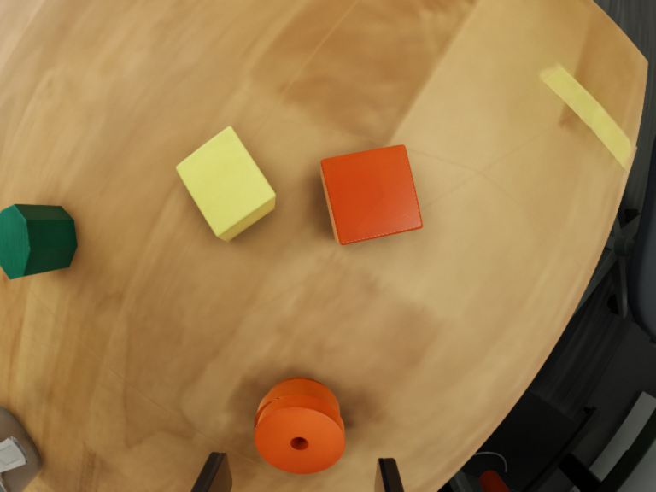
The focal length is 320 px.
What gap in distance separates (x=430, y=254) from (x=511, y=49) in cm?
13.0

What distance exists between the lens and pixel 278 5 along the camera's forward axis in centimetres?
13.5

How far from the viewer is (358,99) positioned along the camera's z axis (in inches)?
5.48

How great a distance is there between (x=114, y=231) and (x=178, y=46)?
0.106 m

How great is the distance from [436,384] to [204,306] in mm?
126

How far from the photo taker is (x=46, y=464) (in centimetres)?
15.7

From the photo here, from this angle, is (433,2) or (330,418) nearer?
(330,418)

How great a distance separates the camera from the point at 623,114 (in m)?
0.138

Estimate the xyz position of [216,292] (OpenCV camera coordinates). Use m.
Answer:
(-0.054, 0.022, 0.145)

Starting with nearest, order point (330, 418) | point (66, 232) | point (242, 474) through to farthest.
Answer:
1. point (330, 418)
2. point (66, 232)
3. point (242, 474)

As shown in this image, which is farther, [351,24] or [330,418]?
[351,24]

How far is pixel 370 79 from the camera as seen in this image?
0.138 m

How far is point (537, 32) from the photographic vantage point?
0.135m

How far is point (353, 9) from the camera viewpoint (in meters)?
0.135

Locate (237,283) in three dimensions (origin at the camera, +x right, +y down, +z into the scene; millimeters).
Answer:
(-43, 18, 145)

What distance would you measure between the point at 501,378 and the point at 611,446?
169.9cm

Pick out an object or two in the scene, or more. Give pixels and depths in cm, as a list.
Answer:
- yellow block (217, 174): 11.3 cm
- orange stacking disc (308, 450): 10.9 cm
- green block (40, 226): 11.4 cm
- yellow tape (625, 145): 14.0 cm
- red block (357, 210): 11.4 cm

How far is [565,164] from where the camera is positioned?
5.56 inches
